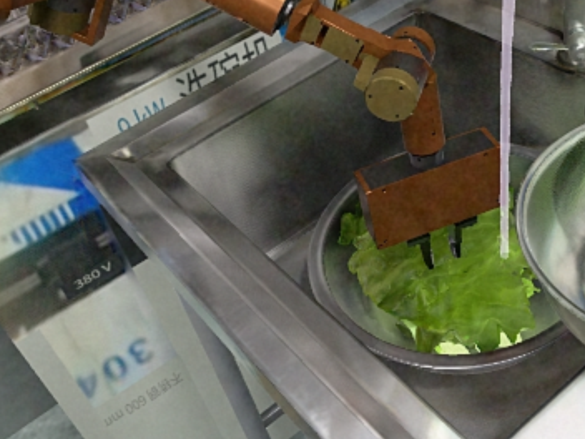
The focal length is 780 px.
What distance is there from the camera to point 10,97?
94.7 centimetres

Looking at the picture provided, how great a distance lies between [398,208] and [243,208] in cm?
25.5

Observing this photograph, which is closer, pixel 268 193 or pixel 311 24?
pixel 311 24

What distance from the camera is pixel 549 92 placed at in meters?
0.909

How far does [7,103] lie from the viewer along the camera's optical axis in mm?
949

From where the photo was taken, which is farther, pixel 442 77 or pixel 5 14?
pixel 442 77

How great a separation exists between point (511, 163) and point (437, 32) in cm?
20.2

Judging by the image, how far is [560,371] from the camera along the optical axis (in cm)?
85.5

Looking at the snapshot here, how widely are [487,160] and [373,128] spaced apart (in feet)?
0.936

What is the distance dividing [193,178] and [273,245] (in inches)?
7.27

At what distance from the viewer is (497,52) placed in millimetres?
947

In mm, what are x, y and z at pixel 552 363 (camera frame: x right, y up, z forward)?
(290, -159, 866)

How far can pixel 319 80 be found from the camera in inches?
38.87

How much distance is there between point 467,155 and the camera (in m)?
0.821

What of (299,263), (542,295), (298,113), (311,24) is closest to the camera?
(311,24)

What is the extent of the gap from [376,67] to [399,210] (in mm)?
187

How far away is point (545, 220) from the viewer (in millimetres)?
672

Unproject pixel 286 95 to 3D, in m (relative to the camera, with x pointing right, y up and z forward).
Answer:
(-0.007, 0.154, 0.968)

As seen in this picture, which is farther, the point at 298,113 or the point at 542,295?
the point at 298,113

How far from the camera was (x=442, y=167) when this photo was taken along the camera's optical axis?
2.681 ft

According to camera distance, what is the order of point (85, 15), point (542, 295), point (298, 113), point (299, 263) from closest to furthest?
point (85, 15), point (542, 295), point (298, 113), point (299, 263)

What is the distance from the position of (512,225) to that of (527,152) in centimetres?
11.6

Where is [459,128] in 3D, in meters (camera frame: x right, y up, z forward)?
(0.243, 0.131, 1.117)
